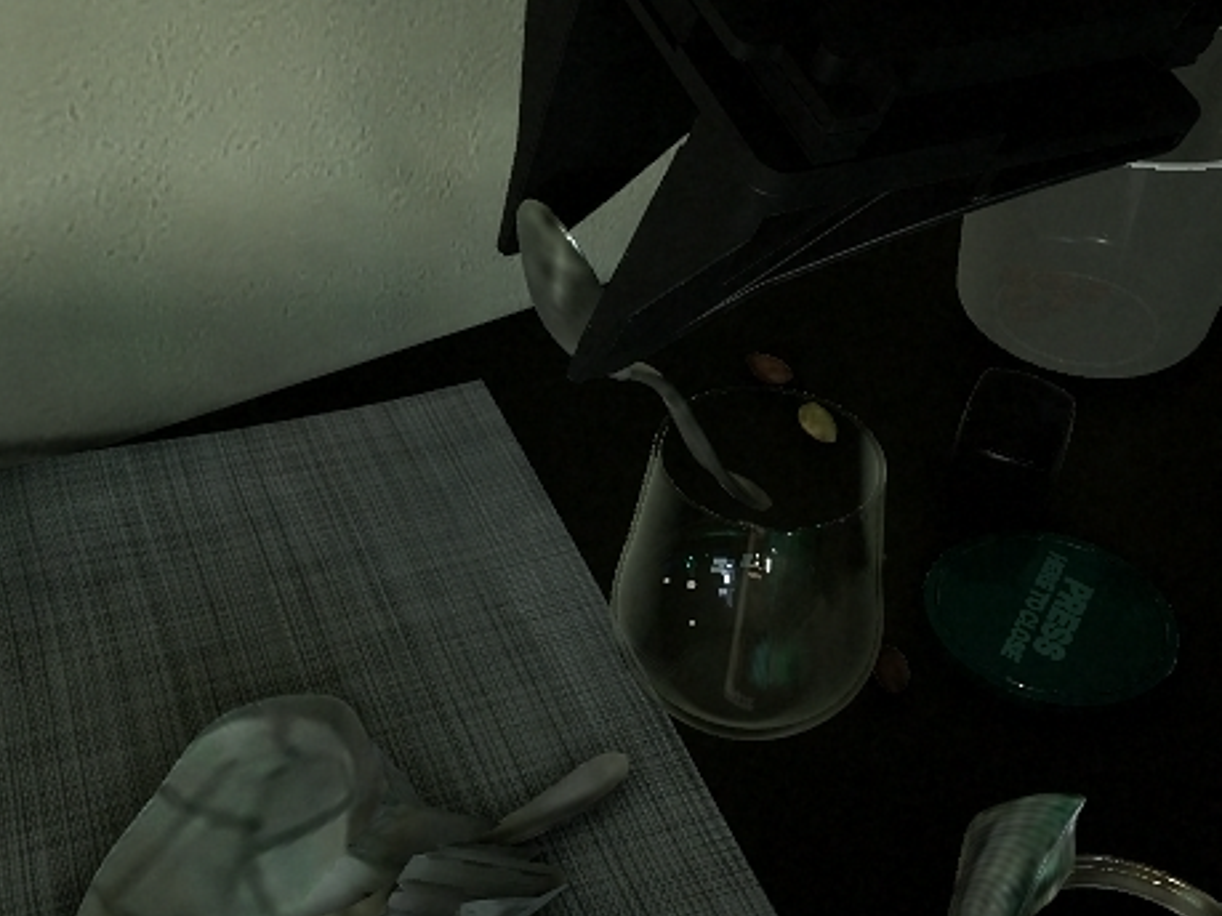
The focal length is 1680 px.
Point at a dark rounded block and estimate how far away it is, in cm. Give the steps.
Pixel: (1007, 411)
Opposite edges: (983, 526), (1033, 375)
Size in the image = √((1033 − 983)² + (526 − 375)²) = 159 px
Real size ≈ 6.2 cm
Depth = focal length × real size / size in the image = 1680 × 6.2 / 159 = 65.5 cm
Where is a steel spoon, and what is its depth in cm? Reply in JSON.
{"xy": [563, 294], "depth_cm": 34.0}
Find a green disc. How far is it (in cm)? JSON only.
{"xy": [1005, 608], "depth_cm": 61.3}
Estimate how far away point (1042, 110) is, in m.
0.300
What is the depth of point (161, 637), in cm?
62.3
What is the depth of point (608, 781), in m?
0.559
